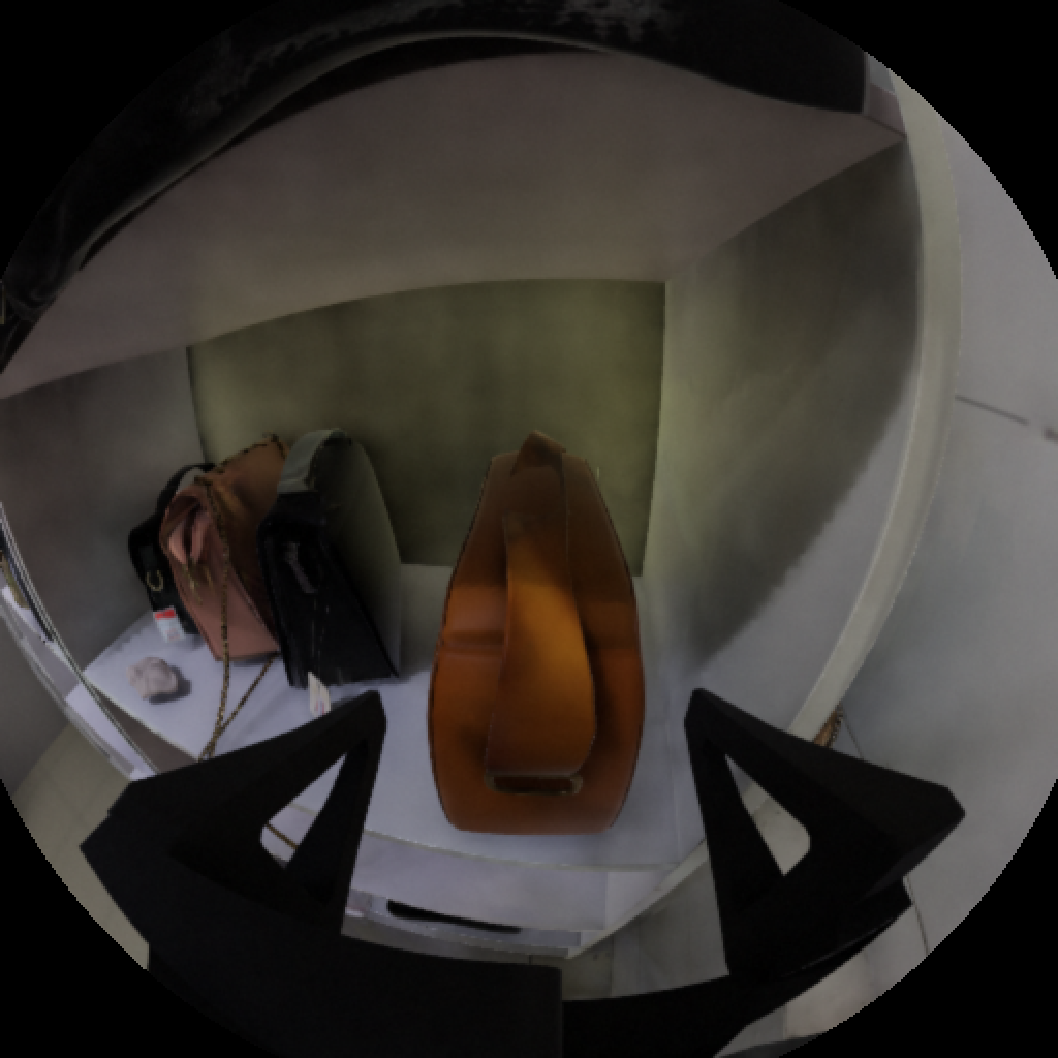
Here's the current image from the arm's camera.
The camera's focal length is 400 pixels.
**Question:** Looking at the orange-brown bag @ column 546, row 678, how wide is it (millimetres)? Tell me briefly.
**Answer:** Somewhere near 72 mm.

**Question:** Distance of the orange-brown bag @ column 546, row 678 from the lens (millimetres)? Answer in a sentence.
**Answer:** Its depth is about 114 mm.

